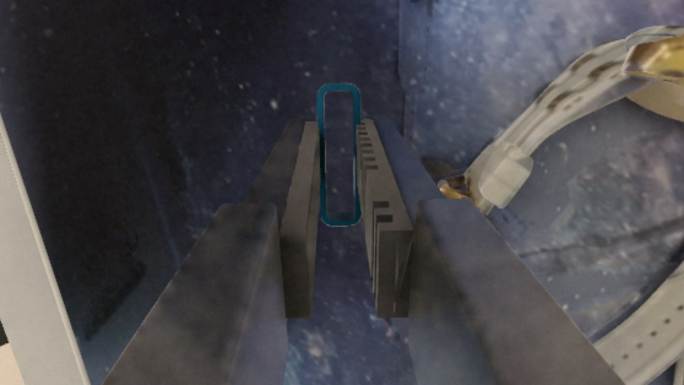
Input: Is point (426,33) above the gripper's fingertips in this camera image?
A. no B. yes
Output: B
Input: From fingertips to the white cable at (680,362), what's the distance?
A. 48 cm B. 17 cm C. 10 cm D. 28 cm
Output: B
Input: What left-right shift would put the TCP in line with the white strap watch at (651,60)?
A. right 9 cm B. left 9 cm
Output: A
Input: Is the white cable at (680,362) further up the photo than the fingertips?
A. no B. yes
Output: A
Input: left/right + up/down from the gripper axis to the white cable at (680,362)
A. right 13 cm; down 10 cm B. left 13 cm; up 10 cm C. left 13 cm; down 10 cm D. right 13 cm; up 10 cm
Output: A
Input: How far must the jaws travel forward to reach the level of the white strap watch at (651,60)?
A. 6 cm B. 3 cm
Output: B
